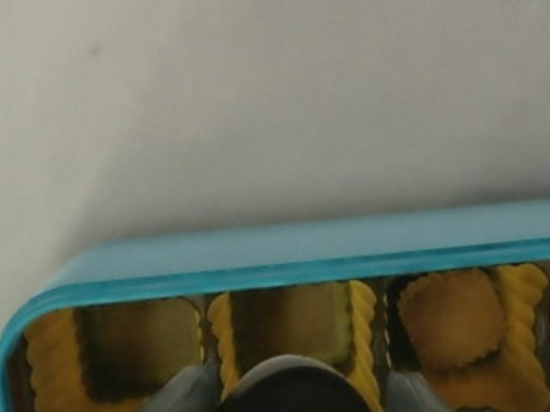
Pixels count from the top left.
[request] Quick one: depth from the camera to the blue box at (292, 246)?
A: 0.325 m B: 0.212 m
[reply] B
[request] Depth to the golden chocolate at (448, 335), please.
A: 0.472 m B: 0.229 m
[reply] B
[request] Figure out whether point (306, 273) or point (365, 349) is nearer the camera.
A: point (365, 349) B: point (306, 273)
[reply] B
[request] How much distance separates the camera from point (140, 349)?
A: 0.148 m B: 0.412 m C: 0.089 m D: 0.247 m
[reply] D
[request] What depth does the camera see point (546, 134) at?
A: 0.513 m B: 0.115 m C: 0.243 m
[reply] C
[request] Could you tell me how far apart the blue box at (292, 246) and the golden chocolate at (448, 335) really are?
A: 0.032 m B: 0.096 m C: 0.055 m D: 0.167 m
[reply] C
